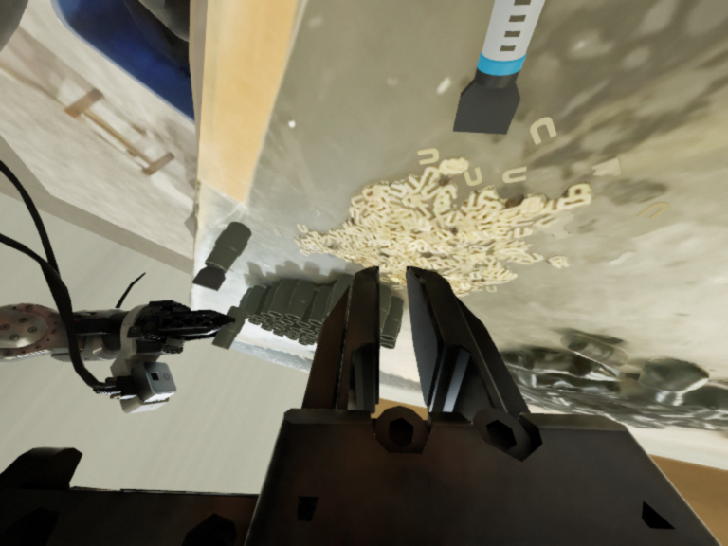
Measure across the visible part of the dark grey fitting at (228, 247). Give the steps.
True size ~ 5.0 cm
Edges: (217, 266), (243, 223)
Size in pixels = sqrt((243 - 217)**2 + (266 - 223)**2) = 50 px
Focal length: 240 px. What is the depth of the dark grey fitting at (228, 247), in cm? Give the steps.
Depth = focal length * true size / size in pixels = 240 * 5.0 / 50 = 24.0 cm
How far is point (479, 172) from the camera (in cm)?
13.6
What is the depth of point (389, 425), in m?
0.026
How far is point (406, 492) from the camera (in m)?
0.020
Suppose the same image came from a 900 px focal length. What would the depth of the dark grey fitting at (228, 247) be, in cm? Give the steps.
Depth = focal length * true size / size in pixels = 900 * 5.0 / 50 = 90.0 cm
